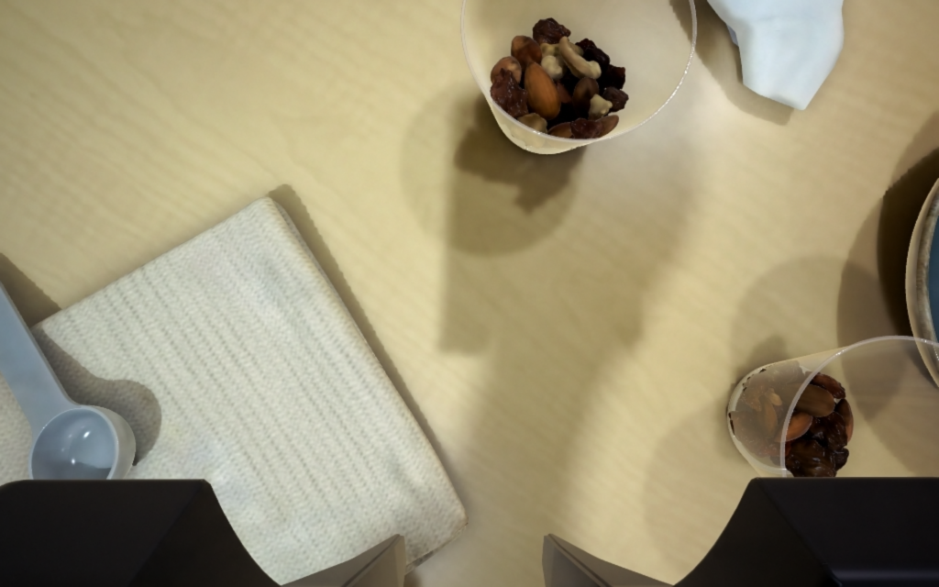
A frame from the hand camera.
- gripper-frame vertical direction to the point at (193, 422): down
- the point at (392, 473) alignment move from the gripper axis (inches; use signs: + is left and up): 1.5, -1.8
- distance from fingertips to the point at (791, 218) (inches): 8.9
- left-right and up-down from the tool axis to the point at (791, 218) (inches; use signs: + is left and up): -6.4, 2.2
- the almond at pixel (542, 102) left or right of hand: right
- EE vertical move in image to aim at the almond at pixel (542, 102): up
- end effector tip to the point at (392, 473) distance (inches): 3.8
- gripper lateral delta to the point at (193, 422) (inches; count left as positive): 5.2
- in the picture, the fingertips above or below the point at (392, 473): below
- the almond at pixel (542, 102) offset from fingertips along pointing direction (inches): 5.3
